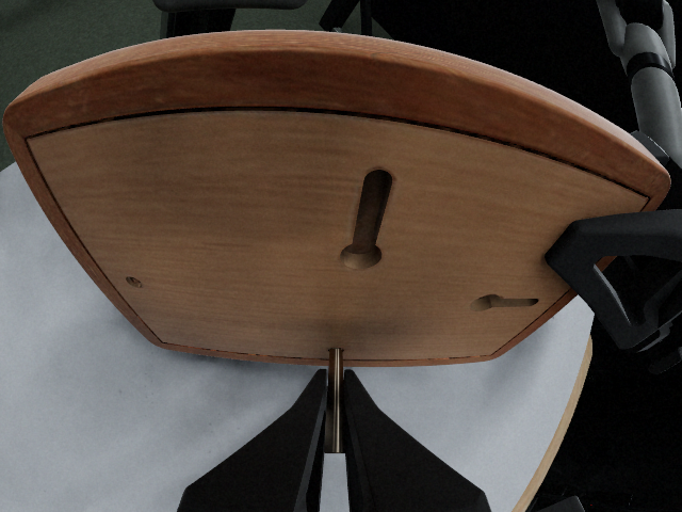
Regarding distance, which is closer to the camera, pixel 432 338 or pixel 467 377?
pixel 432 338

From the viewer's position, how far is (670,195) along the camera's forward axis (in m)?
0.063

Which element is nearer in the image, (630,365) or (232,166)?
(232,166)

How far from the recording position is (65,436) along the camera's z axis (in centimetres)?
8.4

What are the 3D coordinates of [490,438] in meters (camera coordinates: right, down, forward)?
(0.135, 0.165, 0.208)

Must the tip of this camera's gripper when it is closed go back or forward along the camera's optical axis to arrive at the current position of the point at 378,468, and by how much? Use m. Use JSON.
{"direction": "back", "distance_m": 0.063}

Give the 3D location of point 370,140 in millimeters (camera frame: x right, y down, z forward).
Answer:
(5, -18, 44)

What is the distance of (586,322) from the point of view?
1.213ft

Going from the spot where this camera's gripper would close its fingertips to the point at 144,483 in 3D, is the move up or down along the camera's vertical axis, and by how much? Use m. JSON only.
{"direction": "down", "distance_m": 0.069}

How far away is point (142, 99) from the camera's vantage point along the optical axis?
0.035 meters

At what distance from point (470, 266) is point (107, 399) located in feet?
0.547

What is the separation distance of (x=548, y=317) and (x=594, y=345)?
1.540 metres

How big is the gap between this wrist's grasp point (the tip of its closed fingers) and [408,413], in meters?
0.102

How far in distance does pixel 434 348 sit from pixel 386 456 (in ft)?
0.229

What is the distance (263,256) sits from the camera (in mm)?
66

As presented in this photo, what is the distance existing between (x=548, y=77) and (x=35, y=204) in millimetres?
1317

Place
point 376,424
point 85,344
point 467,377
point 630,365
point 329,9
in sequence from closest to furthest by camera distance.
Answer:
point 376,424 < point 85,344 < point 467,377 < point 630,365 < point 329,9

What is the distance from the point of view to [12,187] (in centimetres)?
9.3

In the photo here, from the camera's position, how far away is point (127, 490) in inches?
3.57

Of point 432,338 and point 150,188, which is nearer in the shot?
point 150,188

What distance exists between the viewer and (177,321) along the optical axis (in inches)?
3.72

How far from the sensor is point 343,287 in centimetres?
7.6

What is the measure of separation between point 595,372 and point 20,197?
165.1 cm

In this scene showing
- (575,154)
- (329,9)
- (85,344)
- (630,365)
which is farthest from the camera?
(329,9)

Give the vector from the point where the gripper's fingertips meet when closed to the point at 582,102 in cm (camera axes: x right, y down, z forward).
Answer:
(87.0, -59.8, 60.6)

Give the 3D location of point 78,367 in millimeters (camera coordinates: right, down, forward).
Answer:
(-131, 55, 99)

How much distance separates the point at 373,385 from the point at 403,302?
11.1 cm
